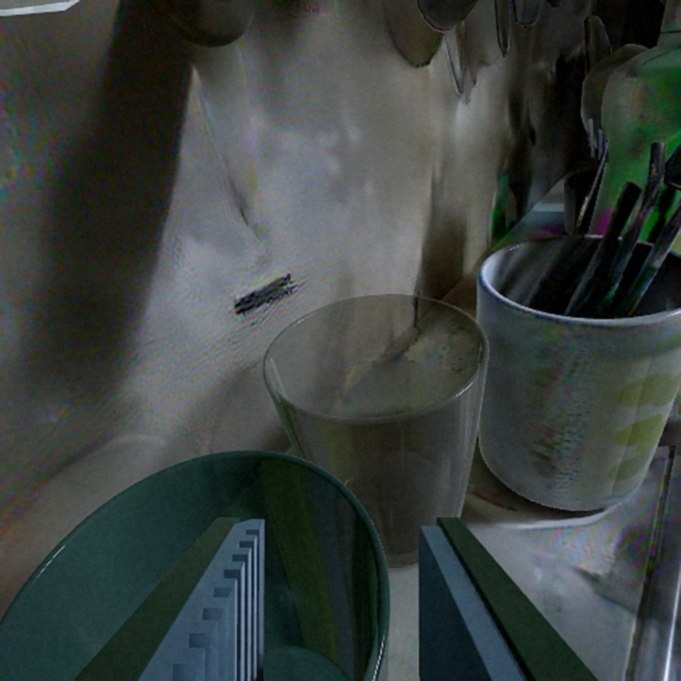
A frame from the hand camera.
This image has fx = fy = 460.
viewer distance to the spot at (414, 23): 27.0 cm
viewer distance to the cutlery at pixel (675, 230): 17.3 cm
viewer distance to the spot at (675, 534): 18.6 cm
viewer distance to the spot at (60, 480): 16.3 cm
viewer distance to the spot at (206, 343): 20.1 cm
viewer distance to the spot at (510, 408): 18.9 cm
